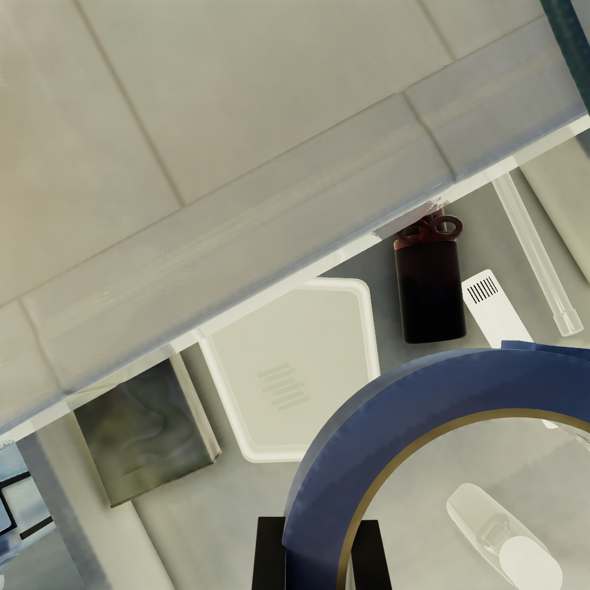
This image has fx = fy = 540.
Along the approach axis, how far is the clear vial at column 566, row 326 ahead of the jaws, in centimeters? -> 22.4cm
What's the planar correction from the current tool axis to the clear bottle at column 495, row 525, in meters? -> 0.102m right; 0.105m down
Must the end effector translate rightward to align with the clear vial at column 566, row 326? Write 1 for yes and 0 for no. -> 1
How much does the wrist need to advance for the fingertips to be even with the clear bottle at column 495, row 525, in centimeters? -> 13.3cm
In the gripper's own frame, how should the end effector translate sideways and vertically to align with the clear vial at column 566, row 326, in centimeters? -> 17.1cm right; 2.6cm down
